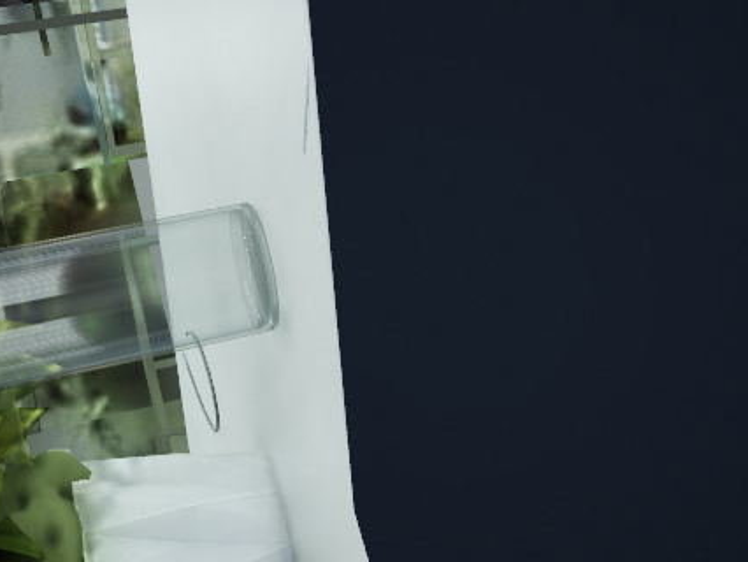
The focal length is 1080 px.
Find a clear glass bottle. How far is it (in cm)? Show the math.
Location: (109, 285)
Opposite edges: (112, 226), (139, 360)
Apparent size = sqrt((139 - 112)^2 + (360 - 226)^2) = 137 px
True size ≈ 6.2 cm
Distance = focal length * true size / apparent size = 1080 * 6.2 / 137 = 48.9 cm
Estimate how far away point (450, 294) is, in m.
0.149
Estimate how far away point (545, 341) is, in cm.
11.2
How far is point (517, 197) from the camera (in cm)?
11.2
